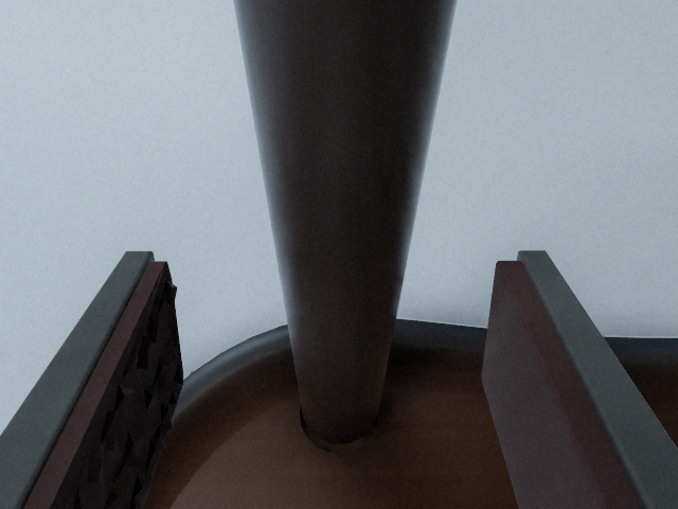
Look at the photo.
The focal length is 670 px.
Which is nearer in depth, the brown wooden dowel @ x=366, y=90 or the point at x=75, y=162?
The brown wooden dowel @ x=366, y=90

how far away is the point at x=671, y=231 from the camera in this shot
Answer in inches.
Approx. 6.0 in

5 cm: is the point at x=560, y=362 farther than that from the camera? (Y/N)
Y

